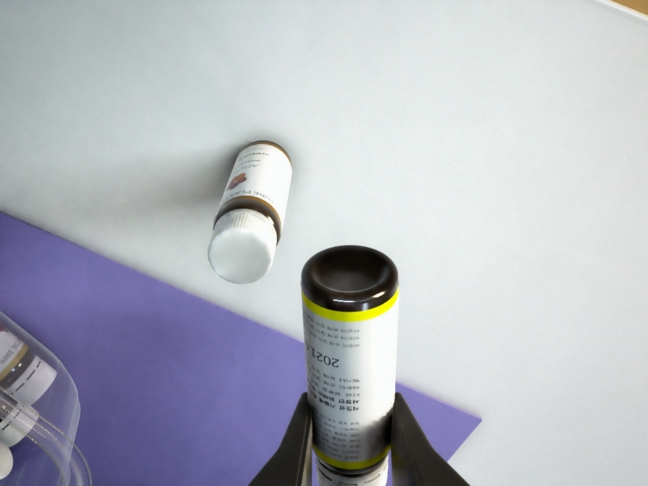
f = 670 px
In terms of distance to the camera, between the spot at pixel [97, 351] and the bottle located at [364, 364] the larger belongs to the spot at pixel [97, 351].
The spot at pixel [14, 185] sits 29.2 centimeters from the camera.
The spot at pixel [335, 447] appears at a camera distance of 17.9 centimeters.
